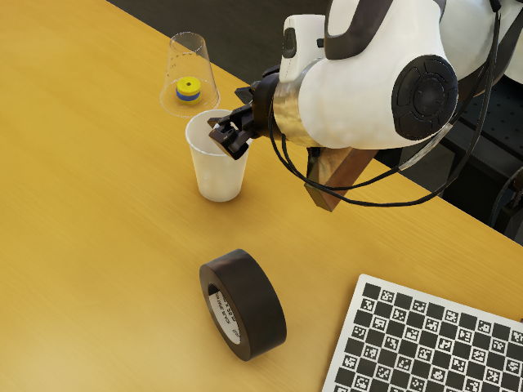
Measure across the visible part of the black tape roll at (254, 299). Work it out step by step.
Actual size ≈ 11.9 cm
Opposite edges: (219, 257), (267, 351)
Size in the image = sqrt((267 - 219)^2 + (351 - 257)^2) = 106 px
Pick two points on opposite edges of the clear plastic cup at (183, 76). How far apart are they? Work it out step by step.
Actual size ≈ 7.5 cm
Opposite edges: (164, 82), (211, 68)
Size in the image = sqrt((211 - 164)^2 + (82 - 68)^2) = 49 px
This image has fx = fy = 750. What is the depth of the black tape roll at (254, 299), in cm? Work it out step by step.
Depth = focal length * actual size / size in the image = 750 * 11.9 / 106 = 84.2 cm
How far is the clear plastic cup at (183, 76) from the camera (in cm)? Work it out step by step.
Depth = focal length * actual size / size in the image = 750 * 7.5 / 49 = 114.8 cm
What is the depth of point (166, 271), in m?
0.976
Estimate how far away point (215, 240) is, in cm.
101.1
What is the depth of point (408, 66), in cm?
61.0
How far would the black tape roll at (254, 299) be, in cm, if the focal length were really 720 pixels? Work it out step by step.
Depth = focal length * actual size / size in the image = 720 * 11.9 / 106 = 80.8 cm
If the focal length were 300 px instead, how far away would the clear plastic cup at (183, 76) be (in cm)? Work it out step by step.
Depth = focal length * actual size / size in the image = 300 * 7.5 / 49 = 45.9 cm
